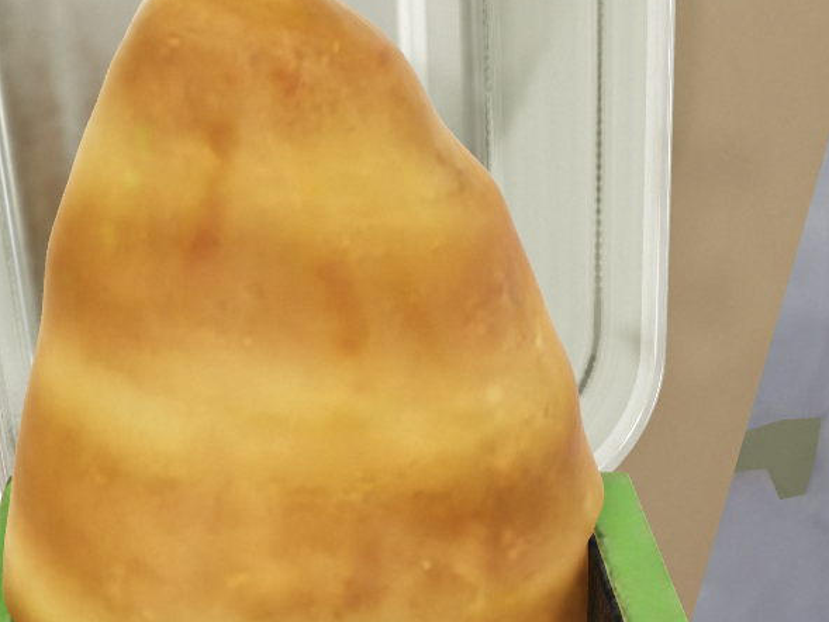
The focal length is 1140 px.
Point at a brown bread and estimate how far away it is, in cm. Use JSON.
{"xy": [370, 562], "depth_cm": 11.2}
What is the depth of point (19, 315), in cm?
23.9
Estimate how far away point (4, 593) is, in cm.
12.5
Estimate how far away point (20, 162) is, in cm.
23.3
